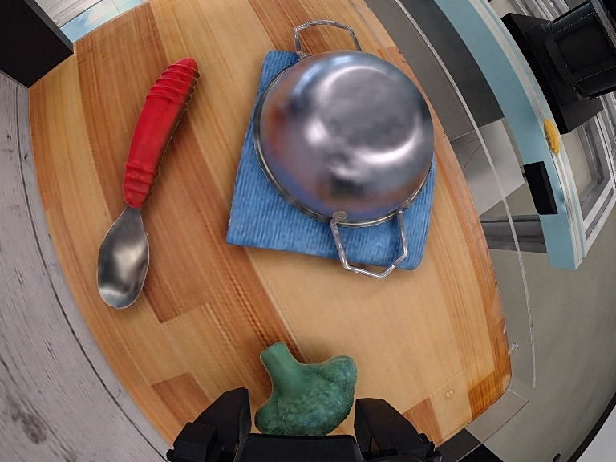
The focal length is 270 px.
The green toy vegetable at pixel (x=310, y=404) has a depth from the camera of 9.6 centimetres.
The actual distance between pixel (x=559, y=305) and the blue cloth at pixel (x=297, y=234) is close to 143.7 centimetres.
The distance from the camera to the silver metal pan at pixel (x=358, y=135) is 10.0 centimetres.
The range from the camera to the spoon at pixel (x=161, y=109) is 10.9 centimetres.
The depth of the blue cloth at pixel (x=297, y=234) is 12.8 centimetres.
